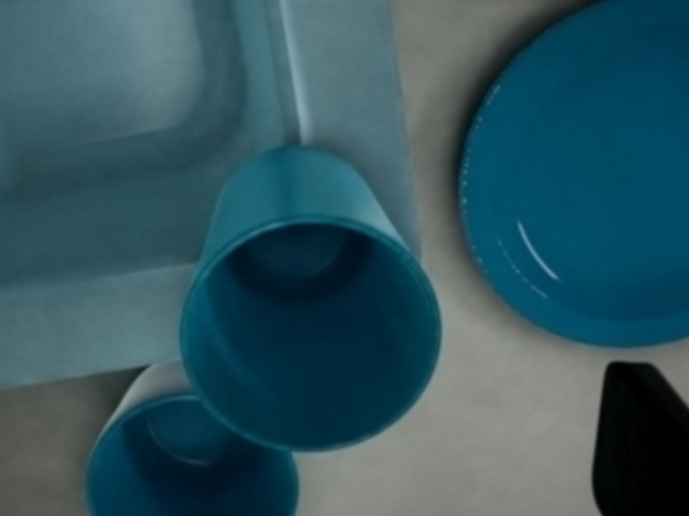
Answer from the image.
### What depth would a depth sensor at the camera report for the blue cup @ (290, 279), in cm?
Estimated at 24.0 cm.

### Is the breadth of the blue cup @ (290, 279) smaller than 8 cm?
yes

